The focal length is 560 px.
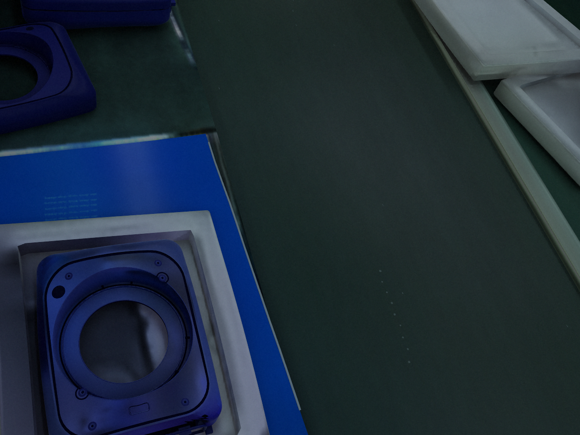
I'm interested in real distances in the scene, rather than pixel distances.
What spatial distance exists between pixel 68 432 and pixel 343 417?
325mm

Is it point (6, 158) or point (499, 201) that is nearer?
point (6, 158)

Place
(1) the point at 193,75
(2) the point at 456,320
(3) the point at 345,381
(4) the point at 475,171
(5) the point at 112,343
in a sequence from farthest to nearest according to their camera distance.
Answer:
(4) the point at 475,171, (1) the point at 193,75, (2) the point at 456,320, (3) the point at 345,381, (5) the point at 112,343

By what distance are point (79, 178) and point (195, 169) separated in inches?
6.21

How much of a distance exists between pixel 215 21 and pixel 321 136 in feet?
1.01

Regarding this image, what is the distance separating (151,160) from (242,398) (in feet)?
1.20

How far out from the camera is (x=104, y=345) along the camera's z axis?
631mm

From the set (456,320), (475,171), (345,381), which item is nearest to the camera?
(345,381)

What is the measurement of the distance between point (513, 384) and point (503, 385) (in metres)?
0.02

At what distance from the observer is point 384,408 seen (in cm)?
71.4

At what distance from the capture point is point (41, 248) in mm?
665

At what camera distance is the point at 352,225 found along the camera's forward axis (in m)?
0.86

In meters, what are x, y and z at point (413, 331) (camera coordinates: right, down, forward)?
(0.174, 0.161, 0.784)

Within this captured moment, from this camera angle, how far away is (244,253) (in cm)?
75.6

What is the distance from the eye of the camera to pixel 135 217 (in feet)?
2.29

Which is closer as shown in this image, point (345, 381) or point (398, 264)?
point (345, 381)

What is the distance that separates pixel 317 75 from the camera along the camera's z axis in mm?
1018

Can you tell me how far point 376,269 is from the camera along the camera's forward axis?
0.82 metres

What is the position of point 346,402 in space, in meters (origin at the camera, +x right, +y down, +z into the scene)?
(0.071, 0.233, 0.706)

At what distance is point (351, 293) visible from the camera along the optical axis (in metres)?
0.79

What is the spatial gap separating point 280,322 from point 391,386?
16.8cm

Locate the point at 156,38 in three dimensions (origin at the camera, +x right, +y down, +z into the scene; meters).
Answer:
(-0.224, -0.299, 0.935)

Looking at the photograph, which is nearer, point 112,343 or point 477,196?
point 112,343
